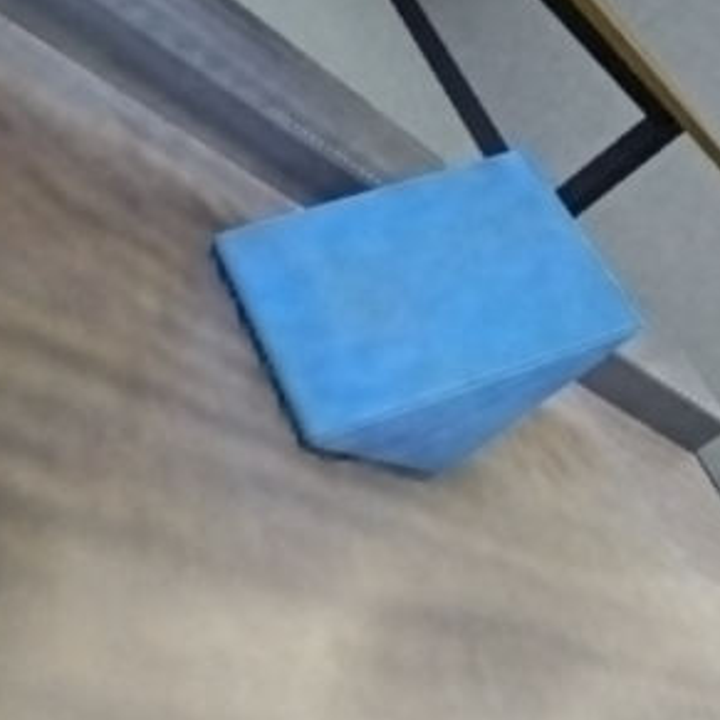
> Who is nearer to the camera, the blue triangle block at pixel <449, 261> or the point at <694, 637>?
blue triangle block at pixel <449, 261>
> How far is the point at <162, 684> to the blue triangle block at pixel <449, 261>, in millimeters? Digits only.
66
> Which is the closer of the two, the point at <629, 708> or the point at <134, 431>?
point at <134, 431>
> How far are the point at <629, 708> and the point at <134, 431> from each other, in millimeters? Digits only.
79
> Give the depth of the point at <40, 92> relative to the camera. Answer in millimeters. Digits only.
120
